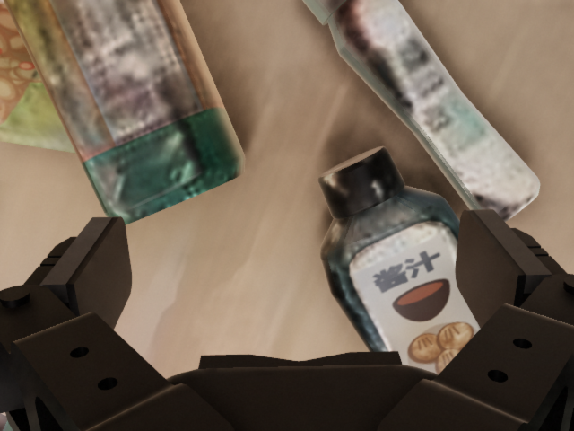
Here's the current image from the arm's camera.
depth at the small slender white container at (378,33): 24.4 cm
the brown tea bottle at (166,124) depth value: 21.9 cm
depth to the spot at pixel (378,176): 24.6 cm
the spot at pixel (414,321) depth: 25.1 cm
